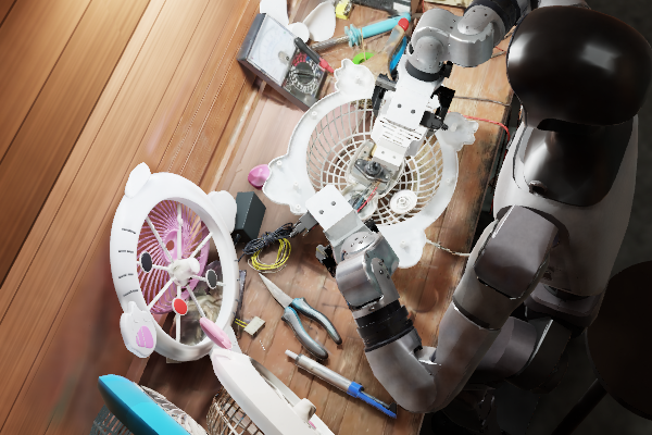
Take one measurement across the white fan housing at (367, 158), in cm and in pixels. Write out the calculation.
Real span ≈ 25.8 cm
Edge pixels: (297, 123), (449, 200)
Span in the image = √((449 − 297)² + (200 − 123)²) = 170 px
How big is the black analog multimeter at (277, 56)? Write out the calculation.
Real span ≈ 15.5 cm
Edge pixels: (247, 32), (321, 90)
Span in the image = √((321 − 247)² + (90 − 32)²) = 94 px
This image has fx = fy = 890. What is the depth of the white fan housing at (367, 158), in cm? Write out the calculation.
Distance = focal length × real span ÷ span in the image = 890 × 25.8 ÷ 170 = 135.1 cm
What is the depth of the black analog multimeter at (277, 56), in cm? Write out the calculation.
Distance = focal length × real span ÷ span in the image = 890 × 15.5 ÷ 94 = 146.8 cm
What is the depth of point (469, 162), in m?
1.455
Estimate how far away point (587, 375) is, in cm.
199.7
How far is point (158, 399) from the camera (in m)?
1.076
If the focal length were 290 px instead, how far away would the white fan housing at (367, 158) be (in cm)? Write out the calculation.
Distance = focal length × real span ÷ span in the image = 290 × 25.8 ÷ 170 = 44.0 cm
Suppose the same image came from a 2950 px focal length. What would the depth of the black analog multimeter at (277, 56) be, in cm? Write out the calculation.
Distance = focal length × real span ÷ span in the image = 2950 × 15.5 ÷ 94 = 486.4 cm
